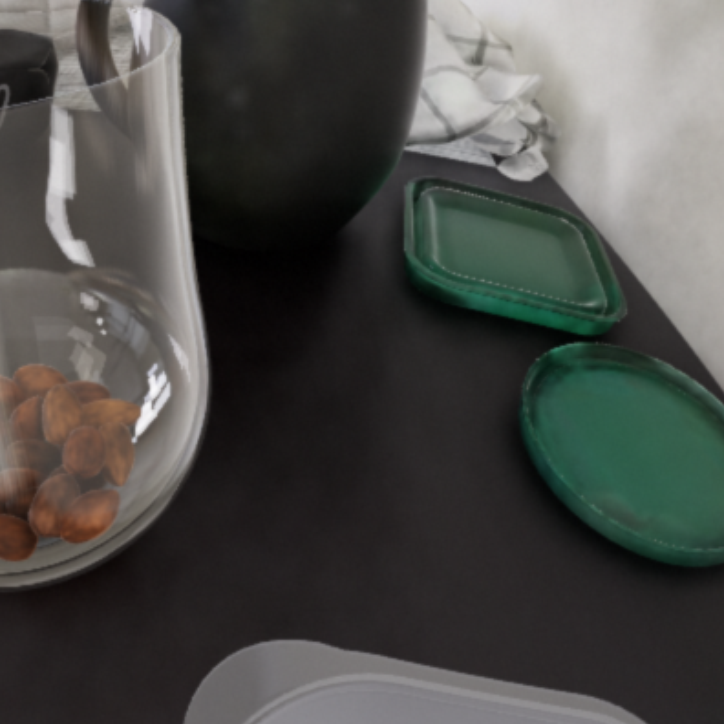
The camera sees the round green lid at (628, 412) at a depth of 9 inches.
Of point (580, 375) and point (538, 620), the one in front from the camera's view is point (538, 620).
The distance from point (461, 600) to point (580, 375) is 4 inches.
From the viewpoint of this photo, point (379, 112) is 9 inches away.
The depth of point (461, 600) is 6 inches.
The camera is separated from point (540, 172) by 14 inches.
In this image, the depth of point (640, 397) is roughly 9 inches.
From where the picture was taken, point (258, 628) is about 6 inches away.
